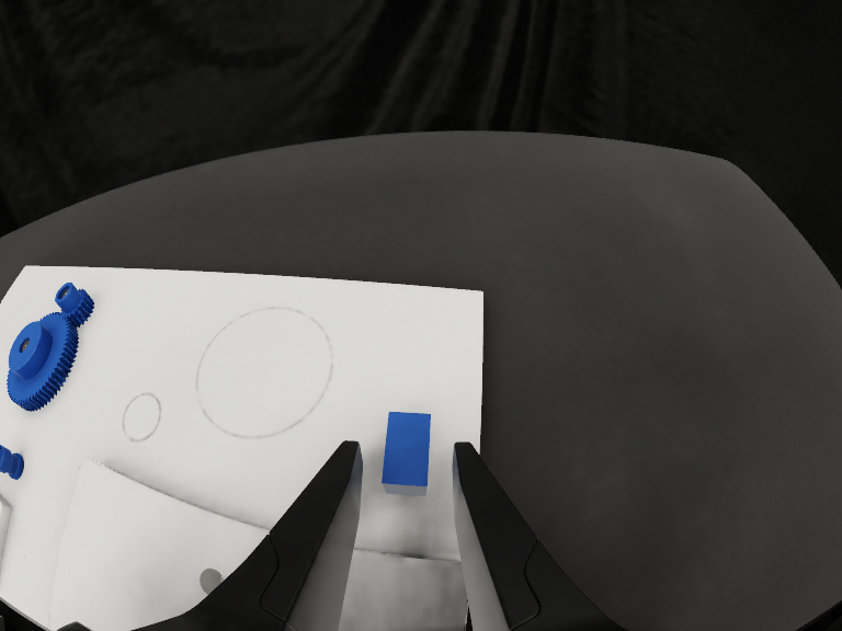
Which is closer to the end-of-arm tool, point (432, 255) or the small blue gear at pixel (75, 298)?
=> point (432, 255)
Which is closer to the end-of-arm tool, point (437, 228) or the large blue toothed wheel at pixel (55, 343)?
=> point (437, 228)
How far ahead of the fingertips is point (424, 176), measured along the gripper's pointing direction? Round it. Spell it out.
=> nineteen centimetres
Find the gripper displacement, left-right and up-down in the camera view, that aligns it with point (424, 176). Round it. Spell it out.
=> one centimetre right; five centimetres up
